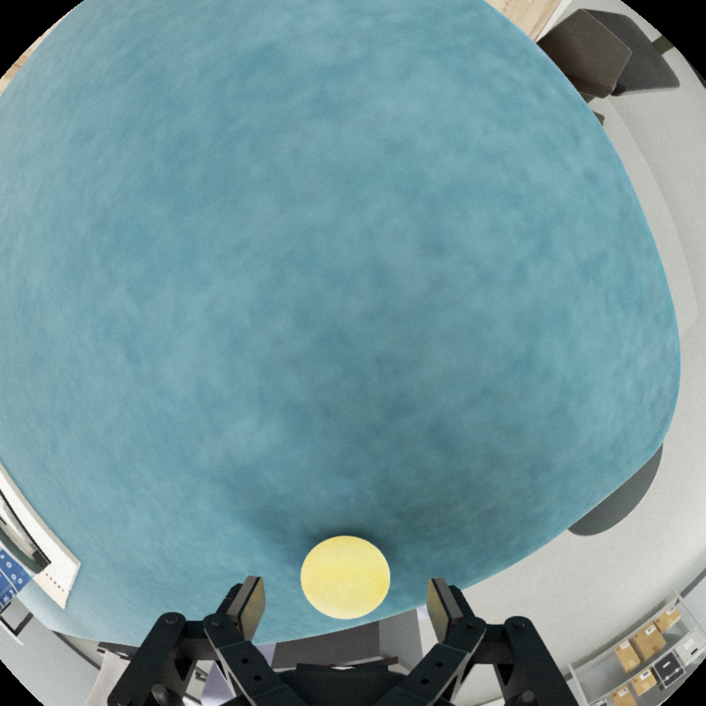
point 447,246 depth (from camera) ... 14 centimeters
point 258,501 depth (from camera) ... 17 centimeters
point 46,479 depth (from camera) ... 18 centimeters
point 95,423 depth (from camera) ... 16 centimeters
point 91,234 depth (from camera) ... 14 centimeters
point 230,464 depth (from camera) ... 16 centimeters
